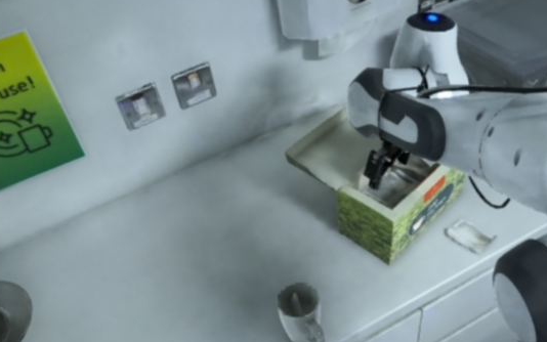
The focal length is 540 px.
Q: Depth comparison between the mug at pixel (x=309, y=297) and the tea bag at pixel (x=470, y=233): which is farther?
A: the tea bag
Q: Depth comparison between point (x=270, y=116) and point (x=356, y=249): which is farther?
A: point (x=270, y=116)
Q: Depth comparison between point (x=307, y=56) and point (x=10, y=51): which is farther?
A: point (x=307, y=56)
